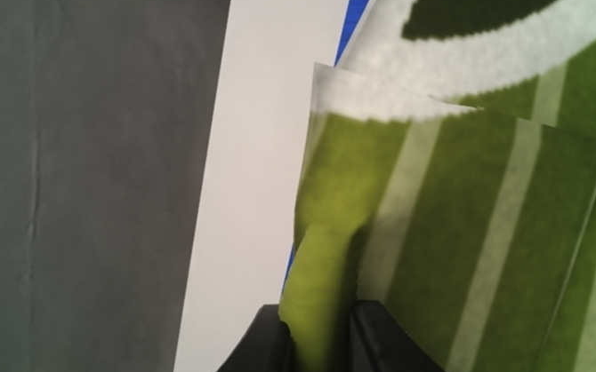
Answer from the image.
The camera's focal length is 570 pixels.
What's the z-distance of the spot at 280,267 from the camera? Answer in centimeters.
34.7

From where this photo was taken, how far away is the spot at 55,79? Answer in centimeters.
73.7

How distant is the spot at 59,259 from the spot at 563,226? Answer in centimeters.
75.5

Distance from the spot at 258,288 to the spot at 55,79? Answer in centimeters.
51.7

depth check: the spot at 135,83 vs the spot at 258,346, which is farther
spot at 135,83

